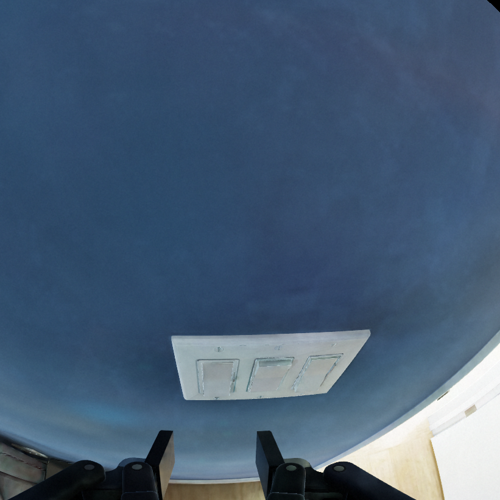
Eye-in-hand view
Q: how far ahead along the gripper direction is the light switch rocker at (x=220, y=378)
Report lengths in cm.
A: 9.6 cm
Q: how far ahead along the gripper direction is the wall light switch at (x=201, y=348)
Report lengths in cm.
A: 6.2 cm
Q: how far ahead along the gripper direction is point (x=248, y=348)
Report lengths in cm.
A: 6.3 cm
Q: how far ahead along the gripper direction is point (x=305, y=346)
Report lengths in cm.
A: 6.5 cm
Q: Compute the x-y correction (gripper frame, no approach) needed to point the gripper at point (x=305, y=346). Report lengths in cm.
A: Right 7.0 cm / up 4.7 cm
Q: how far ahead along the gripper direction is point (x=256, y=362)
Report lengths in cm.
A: 7.7 cm
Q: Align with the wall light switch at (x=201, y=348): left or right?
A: Left
